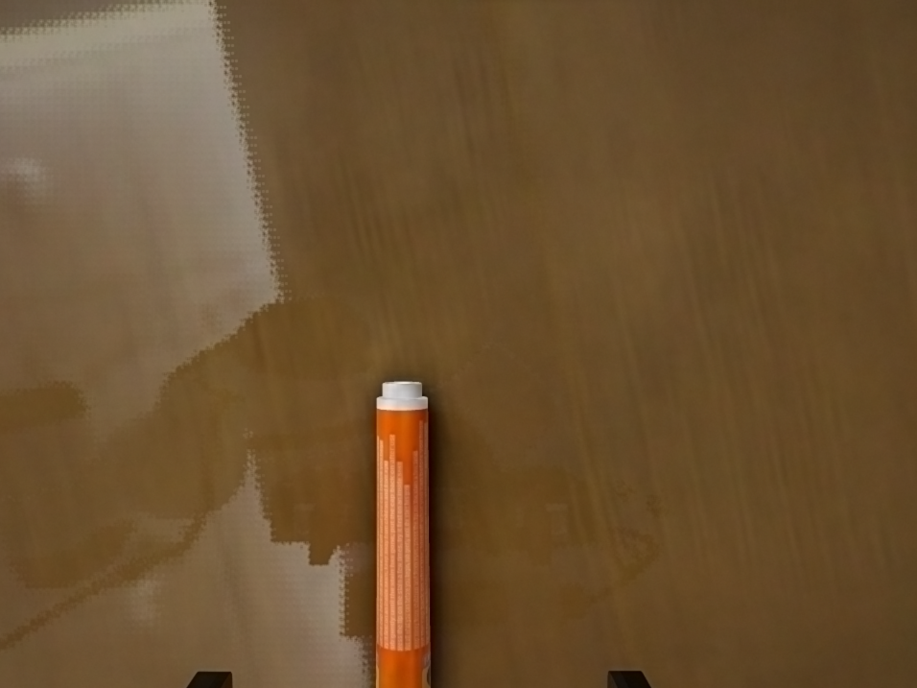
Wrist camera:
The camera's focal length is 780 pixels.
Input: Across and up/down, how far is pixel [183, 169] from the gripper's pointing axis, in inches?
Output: The gripper should go 3 inches left and 5 inches up.
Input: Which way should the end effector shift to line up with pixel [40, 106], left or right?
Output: Going by the photo, left.
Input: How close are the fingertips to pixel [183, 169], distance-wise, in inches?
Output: Looks like 7 inches.
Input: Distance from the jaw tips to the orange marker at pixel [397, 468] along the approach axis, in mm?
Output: Estimated 43 millimeters.
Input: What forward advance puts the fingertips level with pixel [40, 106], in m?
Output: That'd be 0.06 meters.
